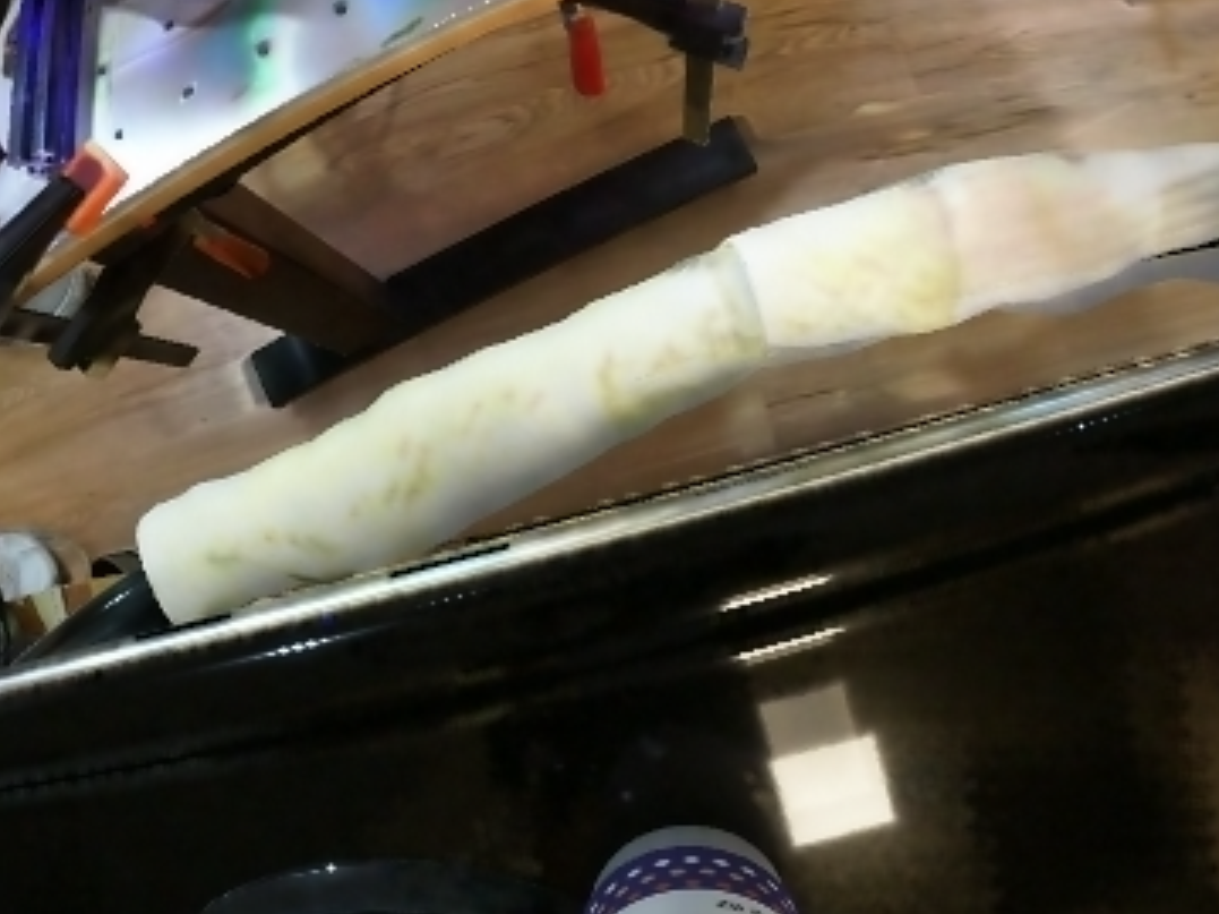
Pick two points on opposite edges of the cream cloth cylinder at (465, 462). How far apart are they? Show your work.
Real span: about 4.7 cm
Edge pixels: (422, 377), (490, 512)
Span in the image = sqrt((490 - 422)^2 + (512 - 377)^2) = 151 px
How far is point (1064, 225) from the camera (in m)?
0.249
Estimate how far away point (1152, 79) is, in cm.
111.8
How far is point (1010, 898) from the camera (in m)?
0.202
